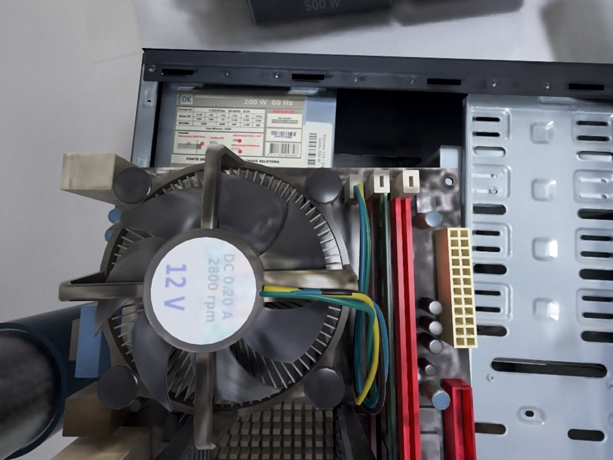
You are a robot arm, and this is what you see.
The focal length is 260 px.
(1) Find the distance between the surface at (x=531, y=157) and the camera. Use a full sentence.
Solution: Relative to the camera, the surface at (x=531, y=157) sits at a depth of 193 mm.
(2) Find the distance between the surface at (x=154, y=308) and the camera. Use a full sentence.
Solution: Relative to the camera, the surface at (x=154, y=308) sits at a depth of 75 mm.
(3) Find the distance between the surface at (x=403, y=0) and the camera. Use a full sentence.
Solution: Relative to the camera, the surface at (x=403, y=0) sits at a depth of 385 mm.
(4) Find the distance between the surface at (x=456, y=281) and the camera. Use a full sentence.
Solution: Relative to the camera, the surface at (x=456, y=281) sits at a depth of 118 mm.
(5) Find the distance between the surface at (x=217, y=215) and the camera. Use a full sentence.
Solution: Relative to the camera, the surface at (x=217, y=215) sits at a depth of 80 mm.
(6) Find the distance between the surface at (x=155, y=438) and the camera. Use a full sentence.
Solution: Relative to the camera, the surface at (x=155, y=438) sits at a depth of 119 mm.
